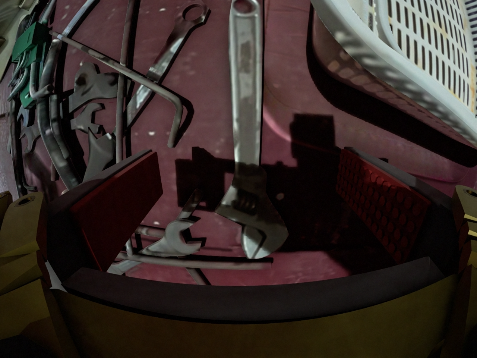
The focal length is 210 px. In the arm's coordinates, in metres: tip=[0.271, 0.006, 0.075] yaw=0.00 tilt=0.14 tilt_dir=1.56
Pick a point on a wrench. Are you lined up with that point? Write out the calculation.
Wrench: pixel (93, 90)
Going straight down, the gripper lands at: (247, 155)
Offset right in the image ≈ -0.119 m
Offset up in the image ≈ 0.057 m
Image right, in the arm's axes = (cos(yaw), sin(yaw)) = (cos(0.00), sin(0.00)) = (1.000, 0.000)
Image up, in the arm's axes = (-sin(yaw), cos(yaw)) = (0.000, 1.000)
Move = offset right × image right + offset up × image up = -0.119 × (1.000, 0.000) + 0.057 × (0.000, 1.000) = (-0.119, 0.057) m
New position = tip + move = (0.271, 0.006) + (-0.119, 0.057) = (0.152, 0.063) m
Distance to move = √((-0.119)² + 0.057²) = 0.132 m
Lined up (within 0.02 m)? 0.132 ≥ 0.02, so no
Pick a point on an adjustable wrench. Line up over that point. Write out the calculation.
Adjustable wrench: pixel (254, 201)
Going straight down, the gripper lands at: (247, 155)
Offset right in the image ≈ 0.004 m
Offset up in the image ≈ -0.032 m
Image right, in the arm's axes = (cos(yaw), sin(yaw)) = (cos(0.00), sin(0.00)) = (1.000, 0.000)
Image up, in the arm's axes = (-sin(yaw), cos(yaw)) = (0.000, 1.000)
Move = offset right × image right + offset up × image up = 0.004 × (1.000, 0.000) + (-0.032) × (0.000, 1.000) = (0.004, -0.032) m
New position = tip + move = (0.271, 0.006) + (0.004, -0.032) = (0.275, -0.026) m
Distance to move = √(0.004² + (-0.032)²) = 0.032 m
Lined up before moving (within 0.02 m)? 0.032 ≥ 0.02, so no
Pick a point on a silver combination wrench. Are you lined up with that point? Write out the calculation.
Silver combination wrench: pixel (180, 36)
Going straight down, the gripper lands at: (247, 155)
Offset right in the image ≈ -0.045 m
Offset up in the image ≈ 0.087 m
Image right, in the arm's axes = (cos(yaw), sin(yaw)) = (cos(0.00), sin(0.00)) = (1.000, 0.000)
Image up, in the arm's axes = (-sin(yaw), cos(yaw)) = (0.000, 1.000)
Move = offset right × image right + offset up × image up = -0.045 × (1.000, 0.000) + 0.087 × (0.000, 1.000) = (-0.045, 0.087) m
New position = tip + move = (0.271, 0.006) + (-0.045, 0.087) = (0.226, 0.093) m
Distance to move = √((-0.045)² + 0.087²) = 0.098 m
Lined up (within 0.02 m)? 0.098 ≥ 0.02, so no
